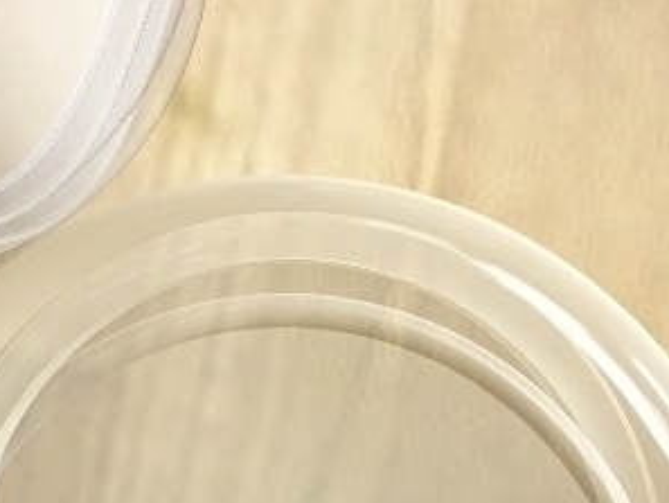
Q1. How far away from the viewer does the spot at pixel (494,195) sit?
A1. About 7.1 inches

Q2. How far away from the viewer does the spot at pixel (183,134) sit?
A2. About 7.1 inches

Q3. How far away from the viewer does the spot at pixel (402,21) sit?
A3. About 7.2 inches

